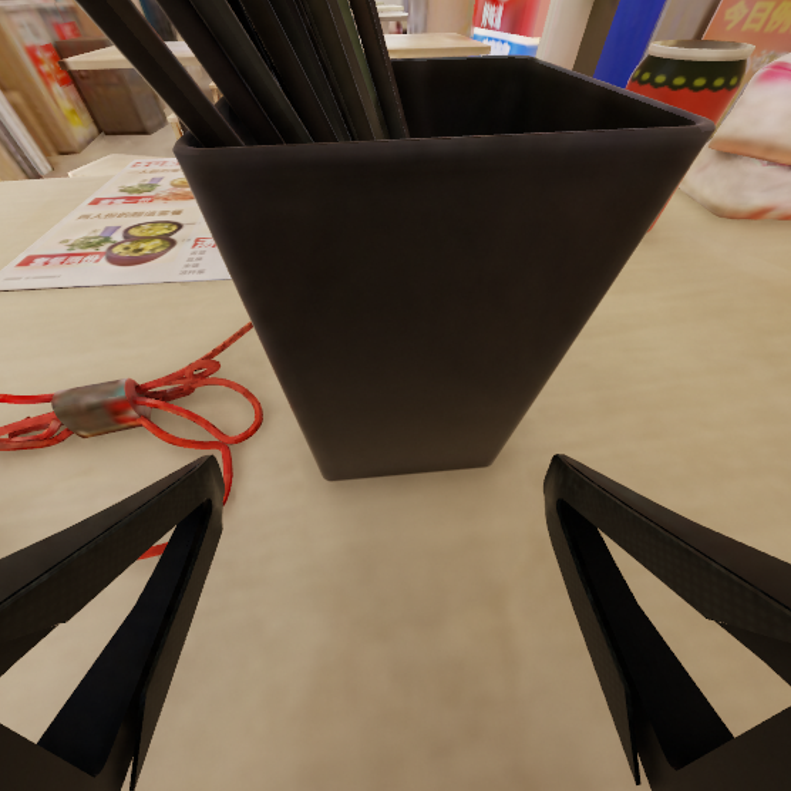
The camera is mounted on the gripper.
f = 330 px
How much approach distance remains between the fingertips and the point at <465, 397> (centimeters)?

1.9 centimetres

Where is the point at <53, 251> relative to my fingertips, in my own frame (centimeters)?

Left 28.0 centimetres / up 2.5 centimetres / forward 23.8 centimetres

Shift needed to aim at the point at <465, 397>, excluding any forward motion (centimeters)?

Right 2.7 centimetres / up 1.4 centimetres

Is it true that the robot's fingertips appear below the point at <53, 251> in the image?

Yes

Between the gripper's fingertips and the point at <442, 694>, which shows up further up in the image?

The gripper's fingertips

